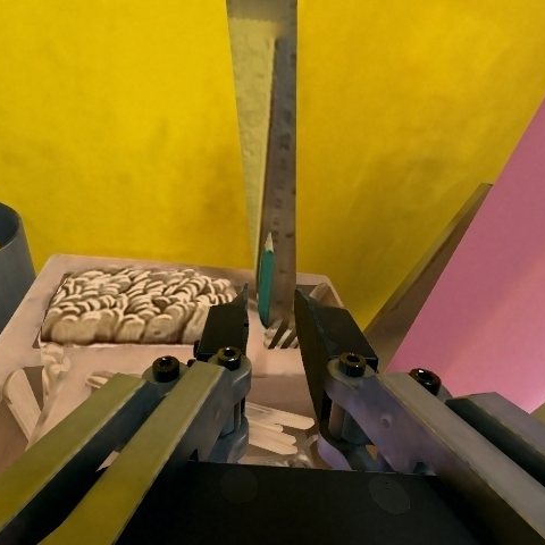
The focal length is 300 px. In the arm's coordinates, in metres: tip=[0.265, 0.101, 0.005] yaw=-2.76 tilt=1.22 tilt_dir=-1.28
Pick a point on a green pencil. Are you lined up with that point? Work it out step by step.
Green pencil: at (266, 270)
Where the gripper would land if lowered straight down: (246, 345)
Gap right in the picture ≈ 0.001 m
Gap up in the picture ≈ 0.022 m
Picture right, in the arm's axes = (cos(yaw), sin(yaw)) = (cos(-2.76), sin(-2.76)) = (-0.928, -0.372)
Picture up, in the arm's axes = (-sin(yaw), cos(yaw)) = (0.372, -0.928)
Move = gap right · picture right + gap up · picture up = 0.001 · (-0.928, -0.372) + 0.022 · (0.372, -0.928) = (0.007, -0.021) m
Target = tip + move = (0.265, 0.101) + (0.007, -0.021) = (0.272, 0.080) m
Distance to move = √(0.007² + (-0.021)²) = 0.022 m
Lined up (within 0.02 m)? 0.022 ≥ 0.02, so no
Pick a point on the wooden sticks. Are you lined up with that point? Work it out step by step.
Wooden sticks: at (261, 420)
Where the gripper would land if lowered straight down: (246, 345)
Gap right in the picture ≈ 0.022 m
Gap up in the picture ≈ -0.017 m
Picture right, in the arm's axes = (cos(yaw), sin(yaw)) = (cos(-2.76), sin(-2.76)) = (-0.928, -0.372)
Picture up, in the arm's axes = (-sin(yaw), cos(yaw)) = (0.372, -0.928)
Move = gap right · picture right + gap up · picture up = 0.022 · (-0.928, -0.372) + (-0.017) · (0.372, -0.928) = (-0.027, 0.008) m
Target = tip + move = (0.265, 0.101) + (-0.027, 0.008) = (0.238, 0.109) m
Distance to move = √((-0.027)² + 0.008²) = 0.028 m
Lined up (within 0.02 m)? 0.028 ≥ 0.02, so no
